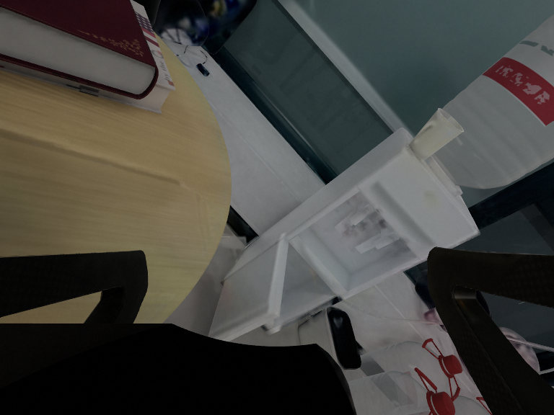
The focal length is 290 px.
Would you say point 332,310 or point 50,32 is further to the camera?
point 332,310

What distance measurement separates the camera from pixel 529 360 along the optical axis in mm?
1231

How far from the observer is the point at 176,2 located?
1147mm

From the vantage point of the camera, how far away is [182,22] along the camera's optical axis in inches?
45.32

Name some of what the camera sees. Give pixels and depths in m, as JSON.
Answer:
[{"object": "white water dispenser", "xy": [362, 248], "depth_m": 0.946}, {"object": "small white cup", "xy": [432, 139], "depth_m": 0.691}]

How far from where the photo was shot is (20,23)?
0.198 metres

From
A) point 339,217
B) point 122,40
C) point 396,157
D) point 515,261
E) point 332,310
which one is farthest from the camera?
point 332,310

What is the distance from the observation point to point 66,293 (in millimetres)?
61

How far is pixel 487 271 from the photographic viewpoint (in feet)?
0.227

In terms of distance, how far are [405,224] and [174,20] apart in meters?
1.125

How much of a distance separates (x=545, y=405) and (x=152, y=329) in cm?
8.6

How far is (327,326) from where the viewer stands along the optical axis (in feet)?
3.904

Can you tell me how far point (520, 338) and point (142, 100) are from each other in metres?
1.737

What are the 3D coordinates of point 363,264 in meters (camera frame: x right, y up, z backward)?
(0.299, -0.195, -0.995)

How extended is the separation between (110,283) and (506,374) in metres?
0.098

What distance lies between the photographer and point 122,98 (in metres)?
0.321

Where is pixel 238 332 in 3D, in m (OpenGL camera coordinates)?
(-0.112, -0.364, -0.842)

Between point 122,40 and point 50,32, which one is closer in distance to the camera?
point 50,32
